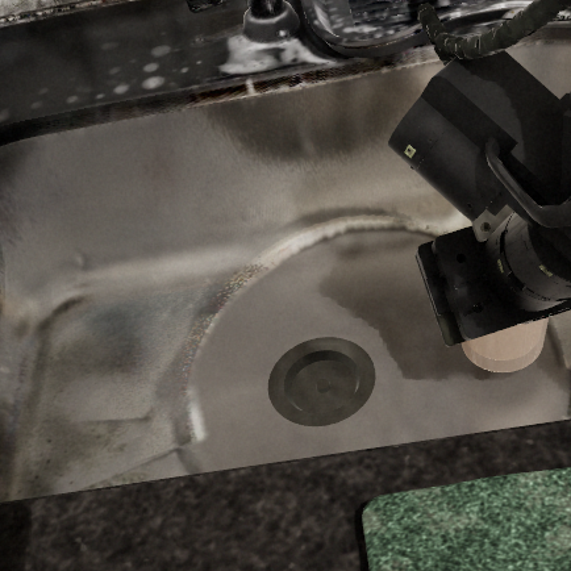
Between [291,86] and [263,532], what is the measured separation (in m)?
0.372

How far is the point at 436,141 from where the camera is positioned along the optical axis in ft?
1.282

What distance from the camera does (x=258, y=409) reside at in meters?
0.639

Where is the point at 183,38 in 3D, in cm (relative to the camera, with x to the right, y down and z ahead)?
(-8.2, -20.2, 70.0)

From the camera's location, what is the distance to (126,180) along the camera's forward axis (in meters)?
0.702

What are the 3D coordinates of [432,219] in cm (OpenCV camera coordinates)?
(12.9, -5.8, 72.1)

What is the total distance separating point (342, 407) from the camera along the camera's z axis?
625 millimetres

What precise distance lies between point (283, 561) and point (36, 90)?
1.530 ft

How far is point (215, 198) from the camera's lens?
715mm

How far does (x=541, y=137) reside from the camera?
1.206ft

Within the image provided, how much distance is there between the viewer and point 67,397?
684 mm

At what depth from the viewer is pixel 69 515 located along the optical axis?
416 mm

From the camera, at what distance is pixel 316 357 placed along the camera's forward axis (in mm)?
668

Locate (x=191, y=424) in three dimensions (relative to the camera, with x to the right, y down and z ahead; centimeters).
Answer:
(-7.1, 10.6, 64.2)
